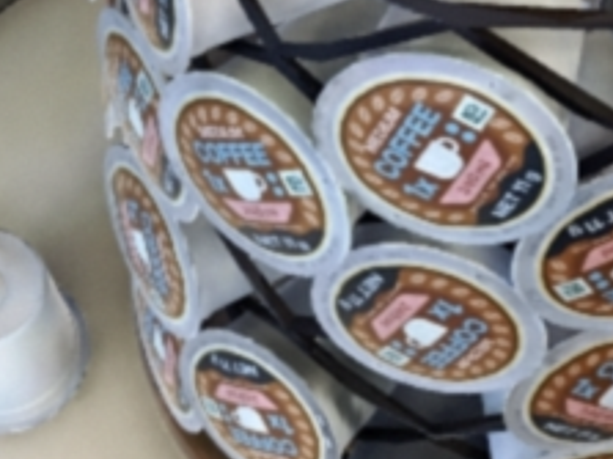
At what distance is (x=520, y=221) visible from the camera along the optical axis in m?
0.462

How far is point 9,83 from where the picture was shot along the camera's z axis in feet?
2.436

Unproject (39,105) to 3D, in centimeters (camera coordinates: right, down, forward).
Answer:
(-8.2, -3.8, 73.9)

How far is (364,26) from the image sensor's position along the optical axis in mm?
490

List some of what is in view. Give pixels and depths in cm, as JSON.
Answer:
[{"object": "coffee pod", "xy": [383, 136], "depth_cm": 45.3}]

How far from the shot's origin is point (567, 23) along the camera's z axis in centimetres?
43.1

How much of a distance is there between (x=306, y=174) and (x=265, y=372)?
4.83 inches

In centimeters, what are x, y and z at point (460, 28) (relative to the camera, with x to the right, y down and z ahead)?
(2.8, -3.6, 43.7)

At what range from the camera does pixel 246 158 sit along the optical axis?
482 millimetres

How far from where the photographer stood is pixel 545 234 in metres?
0.471

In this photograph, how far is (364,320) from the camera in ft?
1.679

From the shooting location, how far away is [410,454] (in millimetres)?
609
